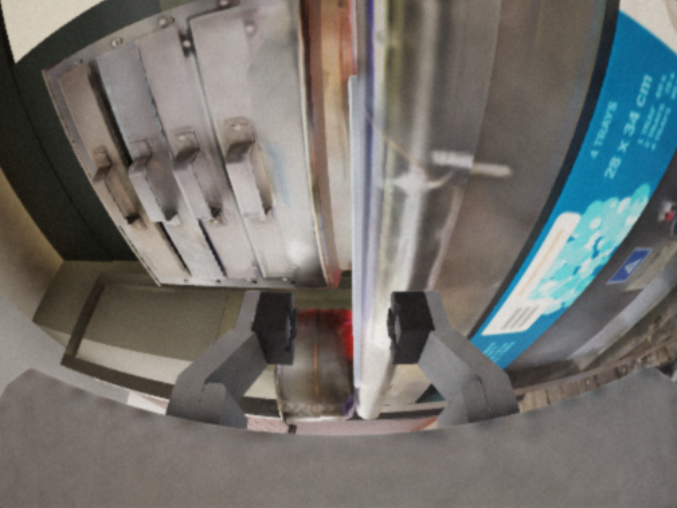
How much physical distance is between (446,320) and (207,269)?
1.190 ft

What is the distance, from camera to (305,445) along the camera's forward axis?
0.043 metres

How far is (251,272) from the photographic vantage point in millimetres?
379

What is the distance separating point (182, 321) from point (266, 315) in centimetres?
134.7

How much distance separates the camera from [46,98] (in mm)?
653

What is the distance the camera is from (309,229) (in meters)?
0.318

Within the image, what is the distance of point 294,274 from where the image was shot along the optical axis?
381 mm

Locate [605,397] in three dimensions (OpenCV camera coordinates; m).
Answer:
(0.063, 0.034, 0.042)

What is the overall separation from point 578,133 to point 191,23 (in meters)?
0.264

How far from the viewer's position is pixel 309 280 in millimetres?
389

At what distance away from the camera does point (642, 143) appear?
0.093 meters

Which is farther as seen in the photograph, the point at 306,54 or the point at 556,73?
the point at 306,54

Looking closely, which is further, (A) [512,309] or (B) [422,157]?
(A) [512,309]

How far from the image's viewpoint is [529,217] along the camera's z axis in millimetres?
110

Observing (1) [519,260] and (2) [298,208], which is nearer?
(1) [519,260]

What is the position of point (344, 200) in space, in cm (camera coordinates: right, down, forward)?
(0.5, -4.2, 23.1)

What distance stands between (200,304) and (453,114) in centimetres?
139.3
